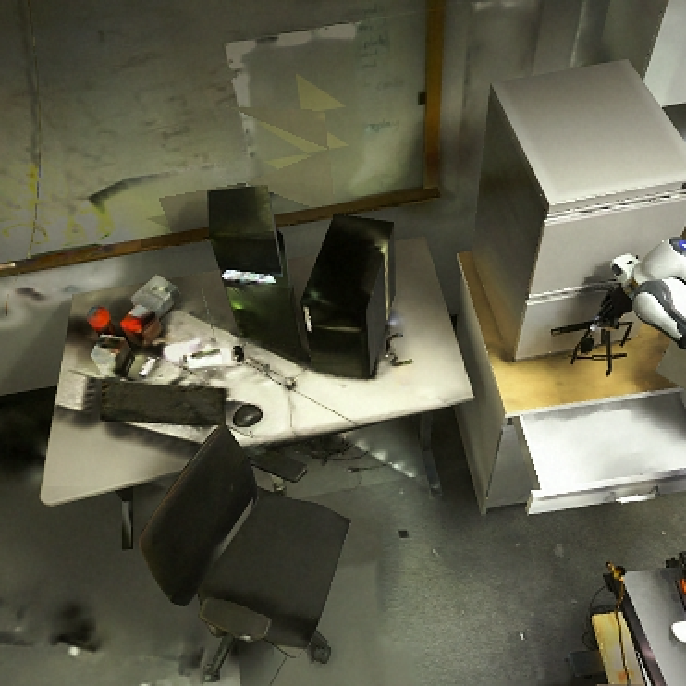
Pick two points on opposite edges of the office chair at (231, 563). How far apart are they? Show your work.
Physical size ≈ 61.1 cm
Opposite edges: (166, 596), (336, 513)
Apparent size = sqrt((336 - 166)^2 + (596 - 513)^2) = 189 px
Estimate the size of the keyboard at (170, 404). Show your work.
Physical size ≈ 42.7 cm
Opposite edges: (102, 401), (225, 407)
Apparent size = sqrt((225 - 102)^2 + (407 - 401)^2) = 123 px
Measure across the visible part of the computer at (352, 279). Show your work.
Physical size ≈ 52.7 cm
Opposite edges: (325, 371), (371, 218)
Apparent size = sqrt((371 - 325)^2 + (371 - 218)^2) = 160 px
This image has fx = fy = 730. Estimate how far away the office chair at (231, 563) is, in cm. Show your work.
Depth = focal length * physical size / apparent size = 730 * 61.1 / 189 = 236.0 cm
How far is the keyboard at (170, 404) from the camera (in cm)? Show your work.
Depth = focal length * physical size / apparent size = 730 * 42.7 / 123 = 253.4 cm
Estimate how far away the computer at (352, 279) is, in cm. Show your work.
Depth = focal length * physical size / apparent size = 730 * 52.7 / 160 = 240.4 cm
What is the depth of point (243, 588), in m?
2.360
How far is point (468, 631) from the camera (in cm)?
266.8
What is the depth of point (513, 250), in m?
2.024
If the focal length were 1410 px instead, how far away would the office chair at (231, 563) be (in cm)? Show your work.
Depth = focal length * physical size / apparent size = 1410 * 61.1 / 189 = 455.8 cm
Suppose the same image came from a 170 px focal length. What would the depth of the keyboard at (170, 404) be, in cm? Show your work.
Depth = focal length * physical size / apparent size = 170 * 42.7 / 123 = 59.0 cm
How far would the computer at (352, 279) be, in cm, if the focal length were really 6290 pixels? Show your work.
Depth = focal length * physical size / apparent size = 6290 * 52.7 / 160 = 2071.8 cm
